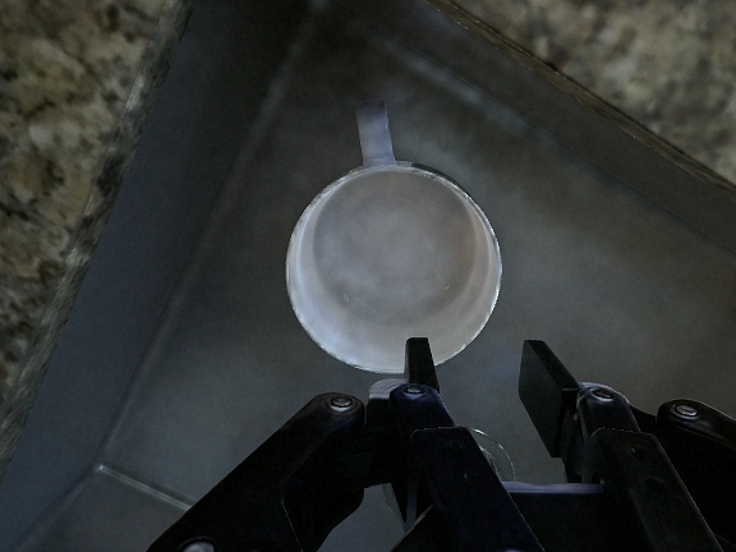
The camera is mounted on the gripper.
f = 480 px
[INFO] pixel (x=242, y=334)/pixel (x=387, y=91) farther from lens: pixel (x=242, y=334)
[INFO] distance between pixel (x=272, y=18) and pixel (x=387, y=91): 9 cm
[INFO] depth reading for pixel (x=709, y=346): 36 cm
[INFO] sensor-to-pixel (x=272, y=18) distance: 27 cm
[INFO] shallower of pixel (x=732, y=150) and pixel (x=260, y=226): pixel (x=732, y=150)
